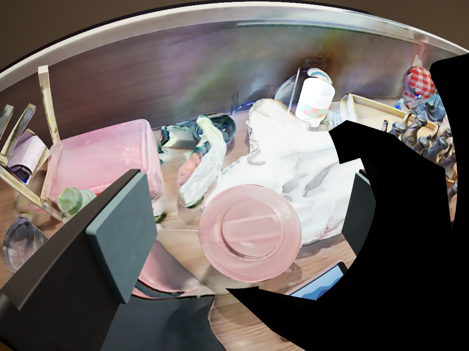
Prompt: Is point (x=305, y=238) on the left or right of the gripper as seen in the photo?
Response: right

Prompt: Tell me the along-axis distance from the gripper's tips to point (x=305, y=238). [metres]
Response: 0.213

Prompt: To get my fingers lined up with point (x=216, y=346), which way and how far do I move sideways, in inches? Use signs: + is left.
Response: 1.3

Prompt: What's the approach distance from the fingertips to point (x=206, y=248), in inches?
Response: 4.4

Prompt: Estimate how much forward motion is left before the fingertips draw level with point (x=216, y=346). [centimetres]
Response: 8.3

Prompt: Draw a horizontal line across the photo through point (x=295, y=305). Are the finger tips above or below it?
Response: above

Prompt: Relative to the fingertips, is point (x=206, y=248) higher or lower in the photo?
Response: lower

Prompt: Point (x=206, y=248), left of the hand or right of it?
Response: left

